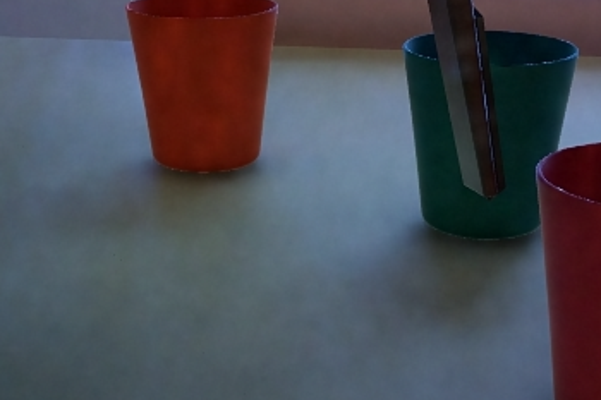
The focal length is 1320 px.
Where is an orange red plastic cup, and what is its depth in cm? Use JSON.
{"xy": [210, 40], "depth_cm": 62.9}
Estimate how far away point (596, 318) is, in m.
0.38
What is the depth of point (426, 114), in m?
0.56
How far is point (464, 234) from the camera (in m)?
0.57
